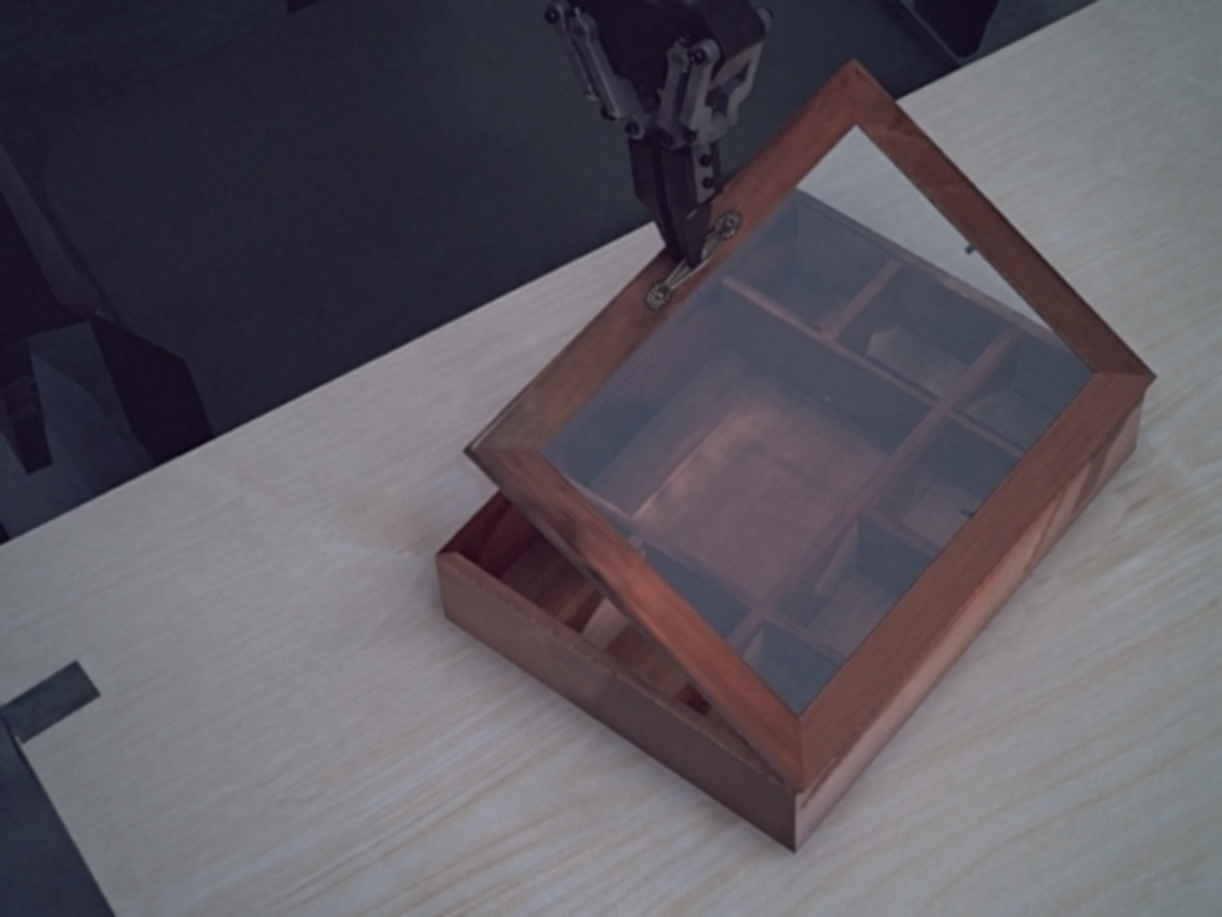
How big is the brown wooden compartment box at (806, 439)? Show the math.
Physical size ≈ 28.1 cm
Edges: (580, 709), (999, 211)
Apparent size = √((999 - 580)² + (709 - 211)²) = 651 px
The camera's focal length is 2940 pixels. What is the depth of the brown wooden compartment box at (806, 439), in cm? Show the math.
Depth = focal length × physical size / apparent size = 2940 × 28.1 / 651 = 126.9 cm
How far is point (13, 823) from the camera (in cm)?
169.8
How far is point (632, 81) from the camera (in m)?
1.187
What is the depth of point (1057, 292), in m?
1.281
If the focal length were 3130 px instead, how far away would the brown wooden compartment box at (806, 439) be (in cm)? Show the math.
Depth = focal length × physical size / apparent size = 3130 × 28.1 / 651 = 135.1 cm
